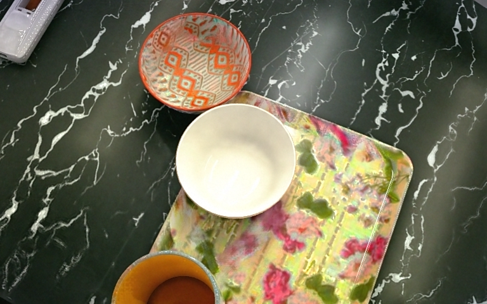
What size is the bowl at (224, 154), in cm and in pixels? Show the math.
Actual size ~ 11.6 cm
Opposite edges: (175, 160), (296, 160)
Apparent size = 296 - 175 = 121 px
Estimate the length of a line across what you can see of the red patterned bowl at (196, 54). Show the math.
Actual size ~ 11.4 cm
Opposite edges: (150, 32), (238, 91)
Apparent size = sqrt((238 - 150)**2 + (91 - 32)**2) = 106 px
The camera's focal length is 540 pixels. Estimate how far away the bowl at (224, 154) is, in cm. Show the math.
Depth = focal length * actual size / apparent size = 540 * 11.6 / 121 = 51.8 cm
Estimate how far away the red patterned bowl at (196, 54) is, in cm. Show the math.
Depth = focal length * actual size / apparent size = 540 * 11.4 / 106 = 58.1 cm
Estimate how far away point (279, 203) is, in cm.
56.4
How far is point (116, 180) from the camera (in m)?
0.58
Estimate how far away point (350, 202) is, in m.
0.56
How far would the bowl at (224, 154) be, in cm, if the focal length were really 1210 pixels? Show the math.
Depth = focal length * actual size / apparent size = 1210 * 11.6 / 121 = 116.0 cm
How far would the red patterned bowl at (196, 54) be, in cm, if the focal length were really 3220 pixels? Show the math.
Depth = focal length * actual size / apparent size = 3220 * 11.4 / 106 = 346.3 cm
